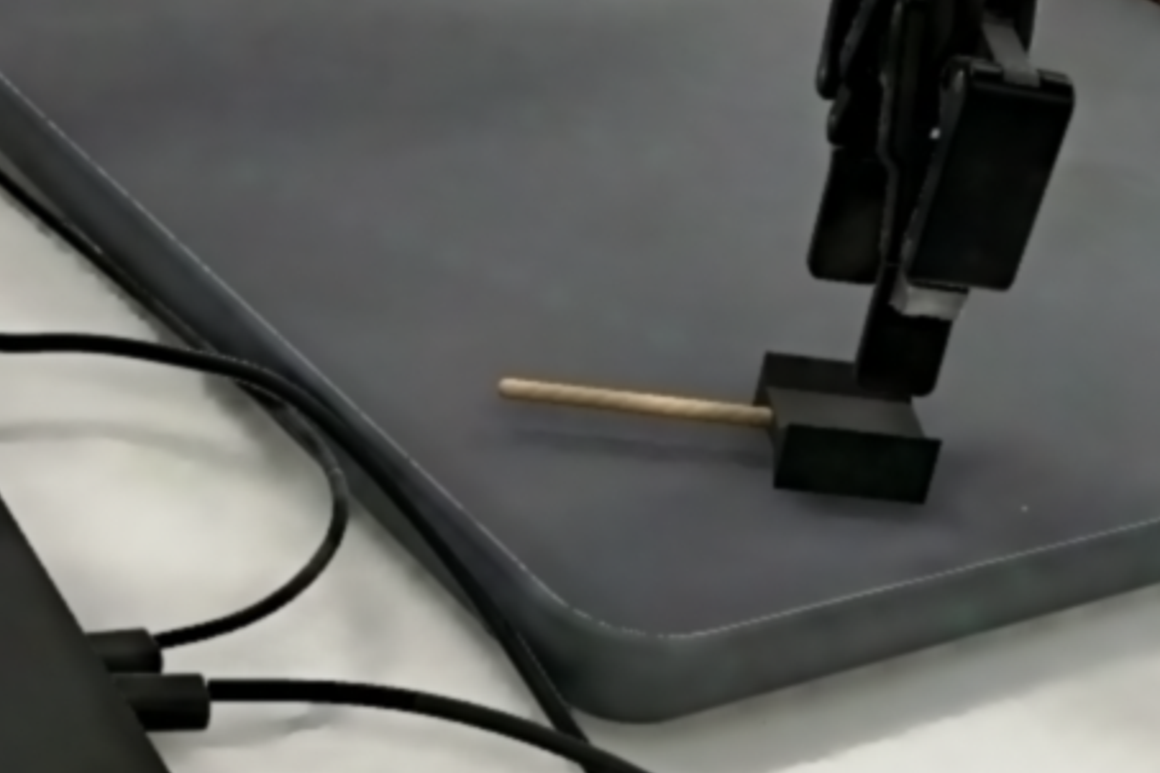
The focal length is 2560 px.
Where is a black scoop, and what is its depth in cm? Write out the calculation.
Position in the image: (861, 462)
Edges: (499, 385), (942, 441)
Apparent span = sqrt((942 - 499)**2 + (441 - 385)**2) = 447 px
Physical span ~ 12.0 cm
Depth = focal length * physical span / apparent span = 2560 * 12.0 / 447 = 68.7 cm
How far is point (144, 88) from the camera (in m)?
0.828
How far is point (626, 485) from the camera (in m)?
0.677
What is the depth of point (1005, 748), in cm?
61.6
